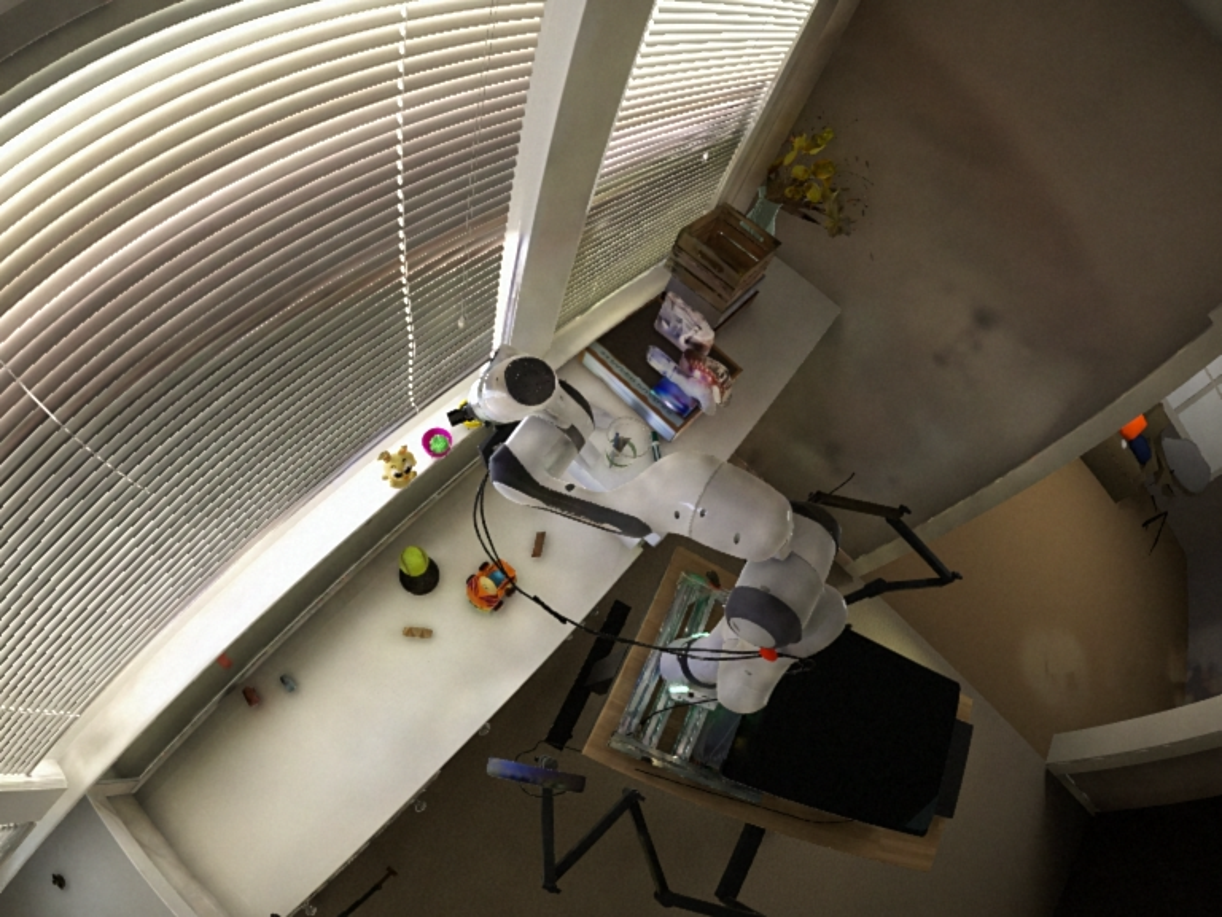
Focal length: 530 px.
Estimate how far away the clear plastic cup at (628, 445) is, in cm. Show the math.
Real size ≈ 10.2 cm
Edges: (628, 417), (628, 466)
Apparent size = 466 − 417 = 49 px
Depth = focal length × real size ÷ apparent size = 530 × 10.2 ÷ 49 = 110.3 cm
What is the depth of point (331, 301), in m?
0.530
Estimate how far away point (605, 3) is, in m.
0.443
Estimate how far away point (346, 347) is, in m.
0.612
